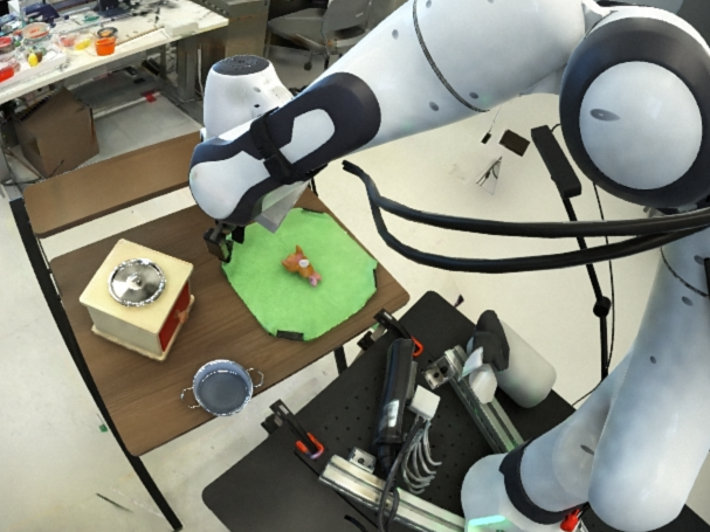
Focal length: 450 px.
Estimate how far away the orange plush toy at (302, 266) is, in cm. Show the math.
Real size ≈ 7.6 cm
Endpoints: (290, 254), (316, 281)
Size in pixels = √((316 − 290)² + (281 − 254)²) = 37 px
Distance from the camera = focal length × real size ÷ size in pixels = 450 × 7.6 ÷ 37 = 92.4 cm
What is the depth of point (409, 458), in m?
0.64
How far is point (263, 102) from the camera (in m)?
0.50
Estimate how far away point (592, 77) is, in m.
0.19
